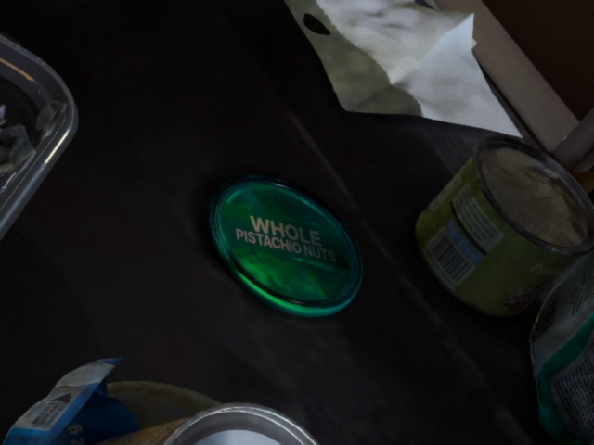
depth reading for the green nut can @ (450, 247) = 55 centimetres
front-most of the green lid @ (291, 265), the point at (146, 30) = the green lid @ (291, 265)
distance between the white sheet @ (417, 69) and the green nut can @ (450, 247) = 19 centimetres
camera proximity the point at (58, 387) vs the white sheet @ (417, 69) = the point at (58, 387)
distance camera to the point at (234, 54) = 60 centimetres
